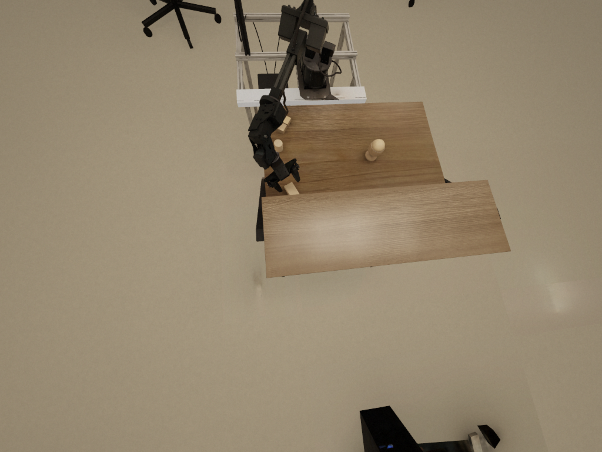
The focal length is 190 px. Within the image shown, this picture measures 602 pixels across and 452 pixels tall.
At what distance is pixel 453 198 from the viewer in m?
0.517

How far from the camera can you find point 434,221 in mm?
499

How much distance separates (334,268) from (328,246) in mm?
54

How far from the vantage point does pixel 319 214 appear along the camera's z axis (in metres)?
0.484

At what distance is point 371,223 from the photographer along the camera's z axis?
48.8 cm

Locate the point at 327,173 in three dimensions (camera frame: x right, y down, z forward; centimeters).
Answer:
(9.2, -17.9, 65.6)

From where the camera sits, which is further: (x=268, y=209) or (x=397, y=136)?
(x=397, y=136)

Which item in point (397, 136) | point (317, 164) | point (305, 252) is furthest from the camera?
point (397, 136)

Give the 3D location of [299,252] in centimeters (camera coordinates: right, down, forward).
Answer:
(-0.4, 6.5, 46.0)

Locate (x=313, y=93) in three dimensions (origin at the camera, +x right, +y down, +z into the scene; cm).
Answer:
(4.6, -50.9, 73.1)

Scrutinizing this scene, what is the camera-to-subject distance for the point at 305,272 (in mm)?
451

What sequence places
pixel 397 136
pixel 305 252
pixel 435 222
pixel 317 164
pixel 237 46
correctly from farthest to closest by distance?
pixel 237 46
pixel 397 136
pixel 317 164
pixel 435 222
pixel 305 252

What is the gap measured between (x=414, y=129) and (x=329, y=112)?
1.073 feet

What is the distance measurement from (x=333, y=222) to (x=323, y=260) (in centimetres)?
9.8

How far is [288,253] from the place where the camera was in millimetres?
458

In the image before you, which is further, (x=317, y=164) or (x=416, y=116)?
(x=416, y=116)

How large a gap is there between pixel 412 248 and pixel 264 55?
899 mm

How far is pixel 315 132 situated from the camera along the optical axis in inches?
27.06

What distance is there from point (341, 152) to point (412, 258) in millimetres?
417

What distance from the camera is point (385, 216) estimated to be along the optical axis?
19.45 inches

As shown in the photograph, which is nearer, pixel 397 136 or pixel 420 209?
pixel 420 209

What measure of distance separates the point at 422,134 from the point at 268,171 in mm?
592

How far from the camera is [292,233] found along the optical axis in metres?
0.469
